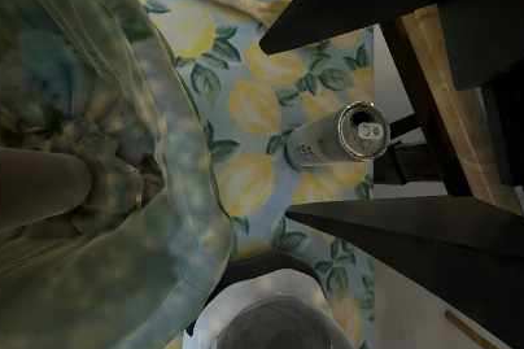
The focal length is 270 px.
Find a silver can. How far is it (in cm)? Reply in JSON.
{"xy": [357, 135], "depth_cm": 24.6}
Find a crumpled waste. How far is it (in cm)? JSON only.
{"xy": [113, 173], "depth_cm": 27.5}
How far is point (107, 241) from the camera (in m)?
0.195
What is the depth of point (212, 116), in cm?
35.5
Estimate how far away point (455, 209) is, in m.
0.089
